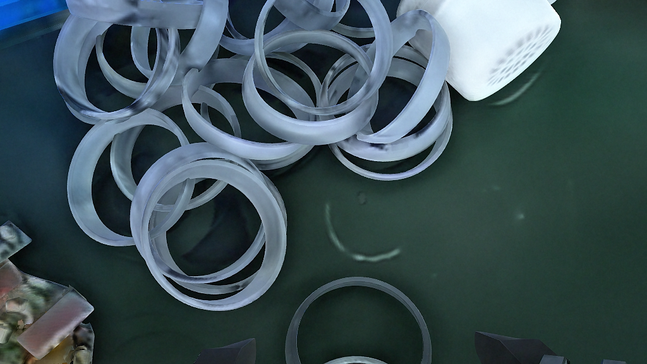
What distance separates the grey ring seen at [294, 328] from the camera? Measure in mm. 259
What distance separates pixel [318, 141] from the camera? Measure in mm. 266
What distance separates pixel [355, 131] from the camera? Measure in mm. 271
What distance separates pixel [317, 83] from the camera? Measure in mm. 299
What distance separates pixel [0, 296] from the camera? Measure in mm. 276
